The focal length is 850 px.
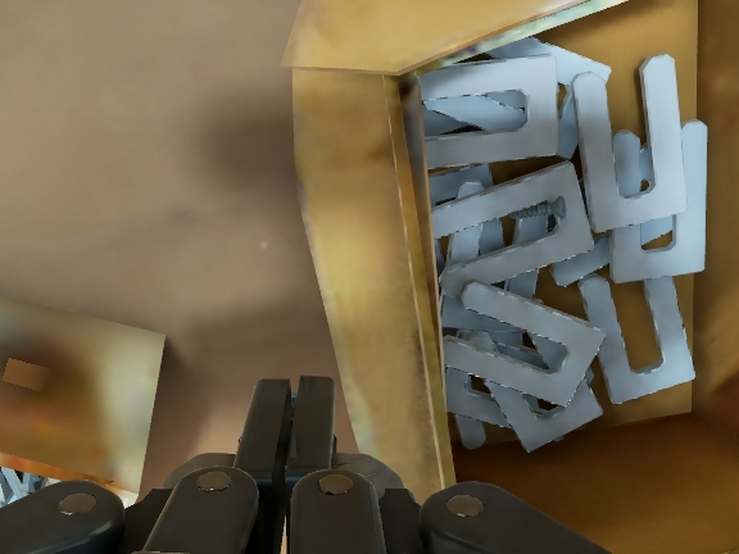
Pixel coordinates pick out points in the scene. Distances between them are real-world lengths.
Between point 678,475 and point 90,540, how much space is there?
8.27 inches

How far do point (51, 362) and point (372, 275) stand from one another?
0.115m

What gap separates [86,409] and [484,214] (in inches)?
5.25

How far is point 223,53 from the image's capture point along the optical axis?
262mm

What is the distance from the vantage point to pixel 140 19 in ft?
0.842

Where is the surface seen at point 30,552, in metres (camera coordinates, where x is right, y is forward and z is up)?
(-0.043, 0.107, -0.035)

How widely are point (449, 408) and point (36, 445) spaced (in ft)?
0.446

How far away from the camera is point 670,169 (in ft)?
0.866

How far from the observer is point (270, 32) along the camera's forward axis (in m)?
0.261

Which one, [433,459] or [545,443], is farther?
[545,443]

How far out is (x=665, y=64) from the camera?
252mm

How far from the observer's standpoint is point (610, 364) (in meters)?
0.297

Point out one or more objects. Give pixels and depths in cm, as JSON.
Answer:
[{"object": "u-shaped packer", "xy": [476, 205], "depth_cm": 26.4}]

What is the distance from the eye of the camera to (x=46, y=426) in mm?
233

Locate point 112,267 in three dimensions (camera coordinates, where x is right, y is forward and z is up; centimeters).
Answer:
(-8.7, 28.4, 0.3)

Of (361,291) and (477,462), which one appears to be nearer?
(361,291)

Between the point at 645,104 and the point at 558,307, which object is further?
the point at 558,307

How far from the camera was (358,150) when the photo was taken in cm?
20.0
